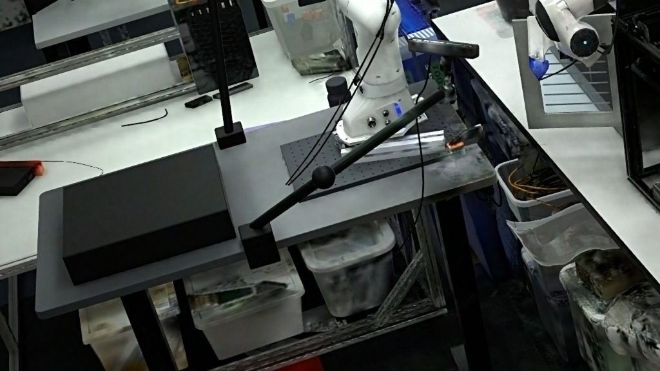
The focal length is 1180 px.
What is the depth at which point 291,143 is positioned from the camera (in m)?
3.264

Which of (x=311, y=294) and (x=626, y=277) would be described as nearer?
(x=626, y=277)

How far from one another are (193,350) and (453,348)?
1.025 meters

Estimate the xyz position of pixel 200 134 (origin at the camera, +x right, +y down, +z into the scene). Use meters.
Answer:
(-0.461, -0.180, 4.183)

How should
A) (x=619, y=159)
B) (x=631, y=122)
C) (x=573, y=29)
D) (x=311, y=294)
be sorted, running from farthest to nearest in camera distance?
(x=311, y=294) → (x=619, y=159) → (x=631, y=122) → (x=573, y=29)

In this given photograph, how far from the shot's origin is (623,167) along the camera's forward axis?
3197 mm

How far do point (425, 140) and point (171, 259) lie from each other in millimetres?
714

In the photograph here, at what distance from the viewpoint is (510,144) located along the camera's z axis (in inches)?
147.19

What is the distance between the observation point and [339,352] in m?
4.178

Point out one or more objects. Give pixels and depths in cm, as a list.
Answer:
- black rectangular box (115, 204): 303.4 cm

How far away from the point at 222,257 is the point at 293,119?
0.664 meters

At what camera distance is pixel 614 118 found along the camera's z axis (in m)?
3.209

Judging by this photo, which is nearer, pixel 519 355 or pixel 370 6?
pixel 370 6

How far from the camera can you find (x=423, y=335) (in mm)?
4160

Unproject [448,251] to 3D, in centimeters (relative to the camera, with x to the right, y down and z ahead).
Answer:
(33.5, 18.7, 333.8)

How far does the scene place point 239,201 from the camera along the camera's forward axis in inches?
121.63

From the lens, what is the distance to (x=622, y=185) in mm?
3126

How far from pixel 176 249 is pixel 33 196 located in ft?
4.310
